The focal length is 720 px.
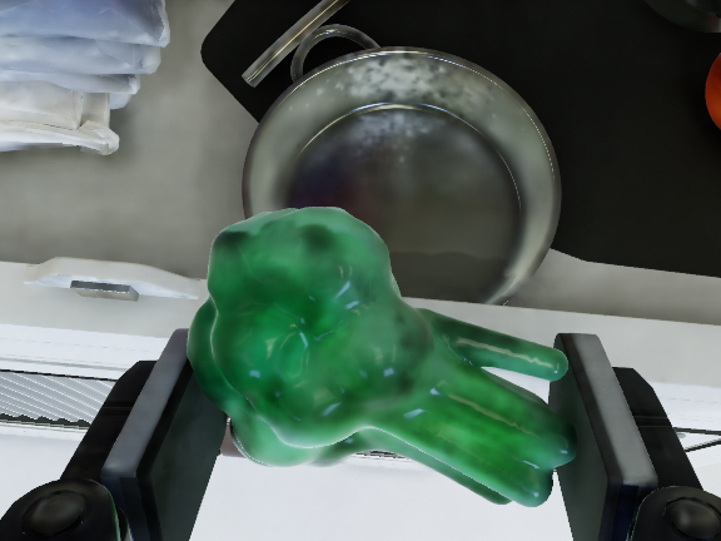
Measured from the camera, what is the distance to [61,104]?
0.21 metres

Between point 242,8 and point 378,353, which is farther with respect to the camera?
point 242,8

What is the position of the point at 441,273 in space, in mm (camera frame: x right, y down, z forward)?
(26, 1, 228)

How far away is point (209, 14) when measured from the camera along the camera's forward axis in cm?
26.6

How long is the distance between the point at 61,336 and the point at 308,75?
10.5 cm

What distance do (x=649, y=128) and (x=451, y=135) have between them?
0.230 feet

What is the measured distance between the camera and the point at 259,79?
23.2 centimetres

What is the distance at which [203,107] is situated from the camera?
0.25 m

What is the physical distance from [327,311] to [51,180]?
0.18 m

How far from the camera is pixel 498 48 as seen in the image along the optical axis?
0.26 meters

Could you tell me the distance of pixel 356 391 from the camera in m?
0.10

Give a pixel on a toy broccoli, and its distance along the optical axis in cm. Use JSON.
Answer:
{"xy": [424, 393], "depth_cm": 10.2}

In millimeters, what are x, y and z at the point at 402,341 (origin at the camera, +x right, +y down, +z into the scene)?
(6, 10, 98)

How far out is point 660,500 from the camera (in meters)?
0.08

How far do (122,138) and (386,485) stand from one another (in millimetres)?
309

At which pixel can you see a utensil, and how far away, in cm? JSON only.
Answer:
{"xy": [279, 51], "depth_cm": 23.1}

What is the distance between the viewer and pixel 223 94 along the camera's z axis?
0.26 meters

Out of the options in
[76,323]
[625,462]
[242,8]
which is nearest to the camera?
[625,462]
